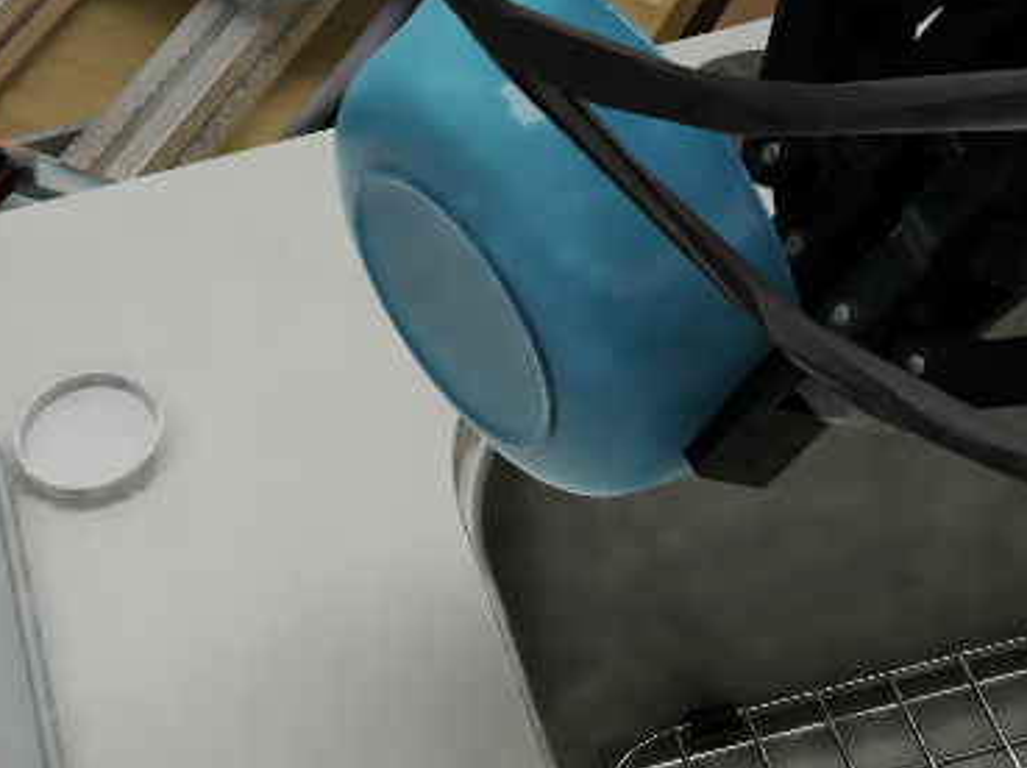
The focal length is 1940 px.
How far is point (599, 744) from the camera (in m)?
0.714
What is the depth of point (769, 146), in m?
0.355
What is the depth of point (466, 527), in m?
0.519
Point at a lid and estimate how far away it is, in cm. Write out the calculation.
Pixel: (70, 443)
Endpoints: (14, 435), (164, 435)
Apparent size = 164 - 14 = 150 px
True size ~ 4.4 cm
Distance = focal length * true size / apparent size = 1940 * 4.4 / 150 = 56.9 cm
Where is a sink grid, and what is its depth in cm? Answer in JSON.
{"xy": [722, 722], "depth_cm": 70.9}
